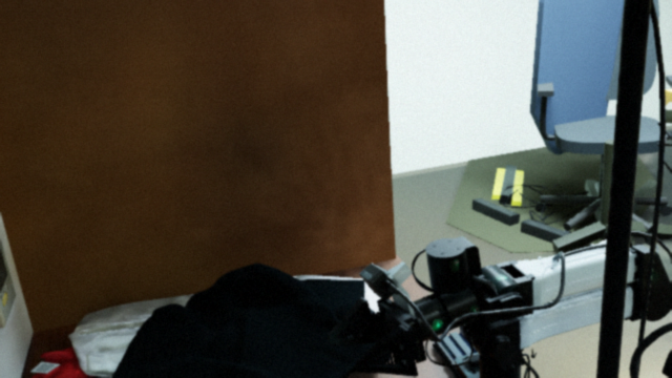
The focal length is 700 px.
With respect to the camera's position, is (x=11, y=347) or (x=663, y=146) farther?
(x=11, y=347)

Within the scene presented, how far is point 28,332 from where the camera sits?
4.635 feet

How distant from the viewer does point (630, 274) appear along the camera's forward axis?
3.463 feet

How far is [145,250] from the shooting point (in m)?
1.456

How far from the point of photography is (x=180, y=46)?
4.371 feet

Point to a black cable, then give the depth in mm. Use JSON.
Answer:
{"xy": [663, 119], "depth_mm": 678}

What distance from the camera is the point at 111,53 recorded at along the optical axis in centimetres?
130.3

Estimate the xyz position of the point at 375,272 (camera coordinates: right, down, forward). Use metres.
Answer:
(0.053, 0.113, 0.954)

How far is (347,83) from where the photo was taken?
1450mm

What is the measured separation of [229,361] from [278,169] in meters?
0.428

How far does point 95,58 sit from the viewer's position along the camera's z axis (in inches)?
51.11

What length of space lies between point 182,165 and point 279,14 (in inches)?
14.10

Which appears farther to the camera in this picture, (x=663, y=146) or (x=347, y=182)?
(x=347, y=182)

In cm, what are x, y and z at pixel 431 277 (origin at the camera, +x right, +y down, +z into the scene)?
(13.4, 12.5, 98.8)

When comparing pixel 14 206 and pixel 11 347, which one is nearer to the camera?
pixel 11 347

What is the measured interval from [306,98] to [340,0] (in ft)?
0.675

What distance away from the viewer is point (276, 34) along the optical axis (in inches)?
54.09

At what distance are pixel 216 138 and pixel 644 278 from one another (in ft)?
2.708
